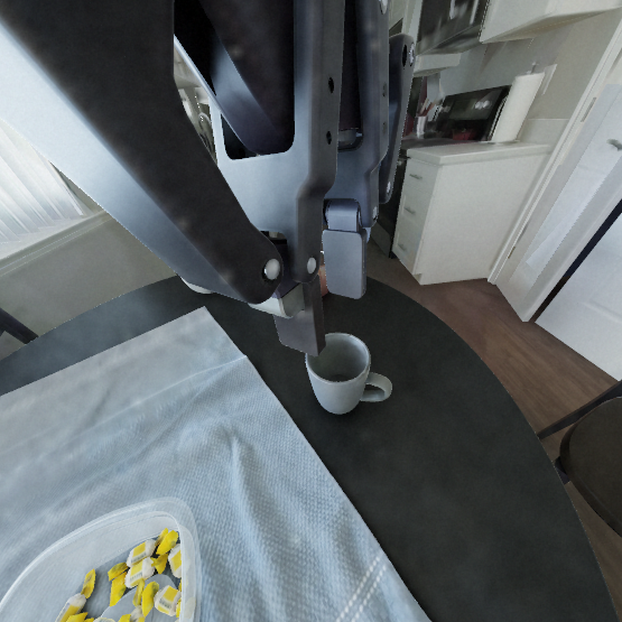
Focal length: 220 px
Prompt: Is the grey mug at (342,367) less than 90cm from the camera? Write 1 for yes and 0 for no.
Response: 1

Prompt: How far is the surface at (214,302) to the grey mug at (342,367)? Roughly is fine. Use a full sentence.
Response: The distance separating the surface at (214,302) and the grey mug at (342,367) is roughly 42cm.

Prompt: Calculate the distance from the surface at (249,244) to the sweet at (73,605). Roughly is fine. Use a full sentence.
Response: The surface at (249,244) and the sweet at (73,605) sit about 41cm from each other.

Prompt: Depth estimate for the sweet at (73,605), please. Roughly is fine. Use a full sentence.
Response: Seen from the camera, the sweet at (73,605) lies at a depth of 21cm.

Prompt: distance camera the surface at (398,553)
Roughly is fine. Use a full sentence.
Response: The camera is separated from the surface at (398,553) by 23cm.

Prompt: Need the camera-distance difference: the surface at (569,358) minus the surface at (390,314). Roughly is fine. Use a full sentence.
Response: The extra depth of the surface at (569,358) over the surface at (390,314) is 72cm.

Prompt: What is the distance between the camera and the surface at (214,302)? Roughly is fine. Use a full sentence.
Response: The distance between the lens and the surface at (214,302) is 61cm.

